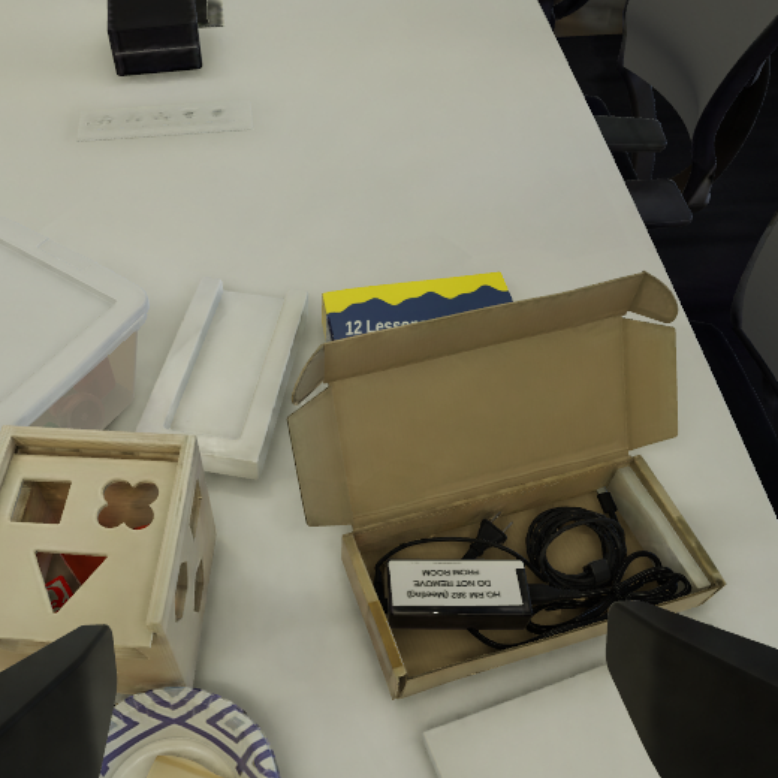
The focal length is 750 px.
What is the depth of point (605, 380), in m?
0.602
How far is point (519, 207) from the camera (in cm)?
88.6
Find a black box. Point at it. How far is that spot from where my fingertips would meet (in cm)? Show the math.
Where the fingertips would meet: pixel (361, 648), depth: about 10.9 cm
Black box: pixel (157, 38), depth: about 103.6 cm
Ahead = object depth - fingertip depth = 103.6 - 10.9 = 92.7 cm
Right of the fingertips: about -20.4 cm
Down from the fingertips: about -57.4 cm
Straight-line distance = sqrt(ahead^2 + right^2 + down^2) = sqrt(92.7^2 + (-20.4)^2 + (-57.4)^2) = 110.9 cm
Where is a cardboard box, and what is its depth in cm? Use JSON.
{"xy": [391, 461], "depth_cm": 58.3}
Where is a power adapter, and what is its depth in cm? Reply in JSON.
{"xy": [449, 588], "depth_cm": 56.9}
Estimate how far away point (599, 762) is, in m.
0.515
